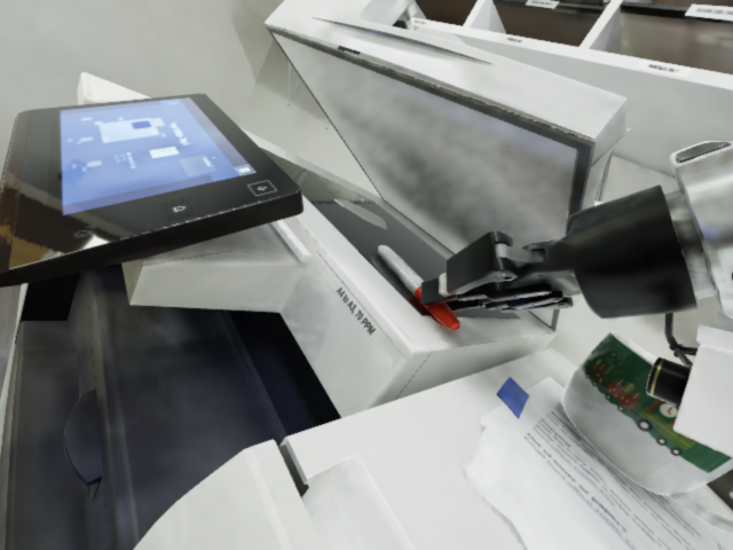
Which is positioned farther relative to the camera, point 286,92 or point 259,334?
point 286,92

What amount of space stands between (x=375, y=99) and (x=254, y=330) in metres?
0.324

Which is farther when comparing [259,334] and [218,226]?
[259,334]

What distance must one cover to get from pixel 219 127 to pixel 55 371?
1.027 ft

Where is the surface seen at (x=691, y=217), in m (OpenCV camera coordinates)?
(0.164, -0.029, 0.146)

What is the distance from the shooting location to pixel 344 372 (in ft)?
0.814

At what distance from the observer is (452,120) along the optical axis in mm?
285

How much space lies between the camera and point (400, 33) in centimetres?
29.9

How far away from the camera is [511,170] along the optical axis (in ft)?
0.888

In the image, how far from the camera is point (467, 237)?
0.529 m

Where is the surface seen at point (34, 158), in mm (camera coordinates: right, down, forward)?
(-259, -92, 260)

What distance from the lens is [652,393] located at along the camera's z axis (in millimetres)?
138

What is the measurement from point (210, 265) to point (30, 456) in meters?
0.240

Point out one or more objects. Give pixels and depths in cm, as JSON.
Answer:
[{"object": "marker", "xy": [407, 276], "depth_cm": 30.9}, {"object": "white mug", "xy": [623, 368], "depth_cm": 24.4}]

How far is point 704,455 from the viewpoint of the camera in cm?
20.8

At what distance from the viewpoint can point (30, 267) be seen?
6.89 inches

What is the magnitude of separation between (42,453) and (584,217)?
0.474 metres

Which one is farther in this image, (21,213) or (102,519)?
(102,519)
